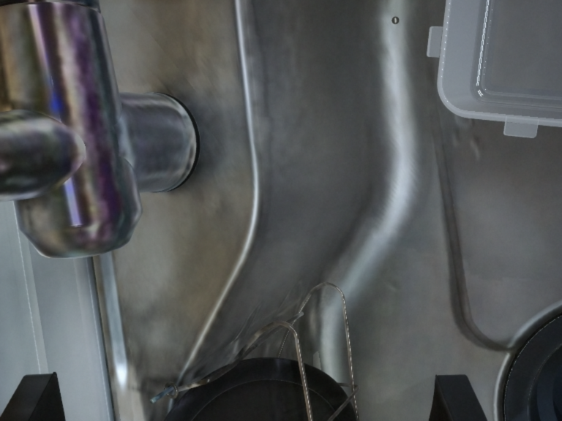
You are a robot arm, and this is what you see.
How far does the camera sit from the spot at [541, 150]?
0.419 m
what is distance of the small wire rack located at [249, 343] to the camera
0.372 m
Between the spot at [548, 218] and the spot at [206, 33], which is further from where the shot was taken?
The spot at [548, 218]
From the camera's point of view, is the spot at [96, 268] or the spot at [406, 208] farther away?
The spot at [406, 208]
